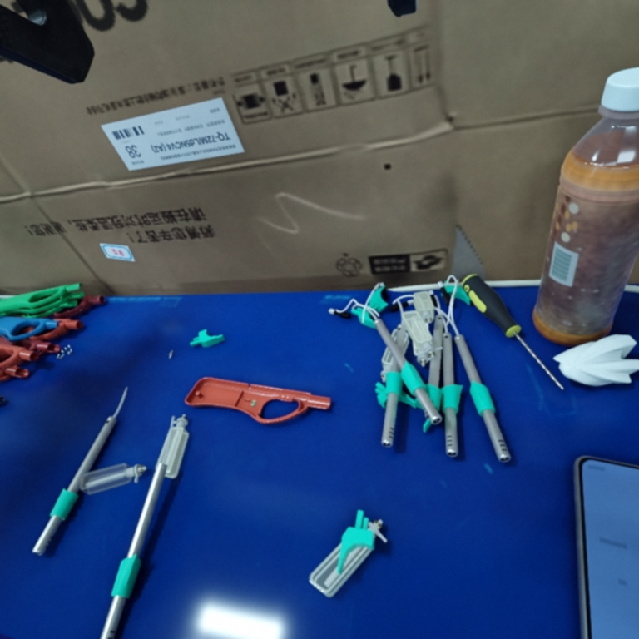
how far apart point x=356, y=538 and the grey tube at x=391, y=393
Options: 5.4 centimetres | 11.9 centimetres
11.9 centimetres
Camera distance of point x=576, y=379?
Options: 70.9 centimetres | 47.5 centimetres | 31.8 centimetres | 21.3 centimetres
31.8 centimetres
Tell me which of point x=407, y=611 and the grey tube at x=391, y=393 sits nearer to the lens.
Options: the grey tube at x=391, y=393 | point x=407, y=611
point x=407, y=611
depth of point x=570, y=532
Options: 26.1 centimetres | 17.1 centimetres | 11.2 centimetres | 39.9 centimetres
26.1 centimetres
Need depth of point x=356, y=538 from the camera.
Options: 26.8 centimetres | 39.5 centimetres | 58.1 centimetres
26.8 centimetres
